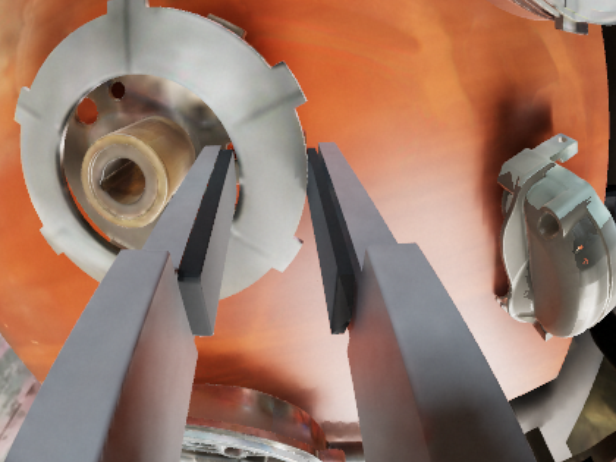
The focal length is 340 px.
Operator: How far is the steel clutch ring at <257, 143> from me, looking through this camera, in cm?
Robot: Its depth is about 7.6 centimetres.
Operator: What distance separates the grey metal mechanical housing at <558, 277> from the steel clutch ring at <257, 143>, in cm?
Robot: They're about 10.2 centimetres apart.
Operator: What's the range from the camera to the grey metal mechanical housing at <558, 277>, in cm?
Robot: It's roughly 9.3 centimetres from the lens.
Operator: Who's closer to the camera, the spot at <118, 49> or the spot at <165, 272>?
Robot: I'd say the spot at <165, 272>.
Operator: How far from the camera would you say the spot at <272, 231> is, in cm?
Robot: Roughly 8.7 centimetres from the viewpoint.
